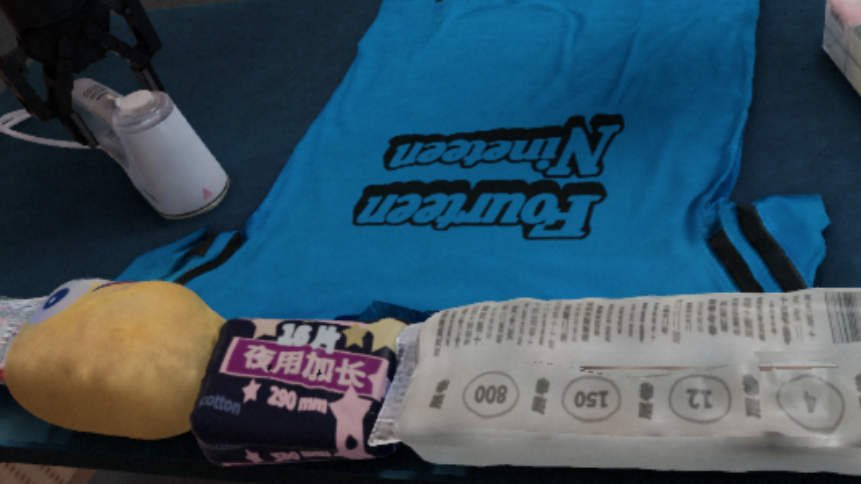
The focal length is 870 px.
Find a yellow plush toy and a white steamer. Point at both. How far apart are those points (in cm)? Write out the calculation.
Yellow plush toy: at (100, 371), depth ≈ 56.7 cm
White steamer: at (164, 167), depth ≈ 80.1 cm
Difference in the image plane ≈ 19.4 cm
Depth difference = 80.1 - 56.7 = 23.4 cm
Total distance = √(difference in the image plane² + depth difference²) = √(19.4² + 23.4²) = 30.4 cm
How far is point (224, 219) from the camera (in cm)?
82.3
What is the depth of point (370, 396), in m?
0.580
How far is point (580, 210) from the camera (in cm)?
72.0
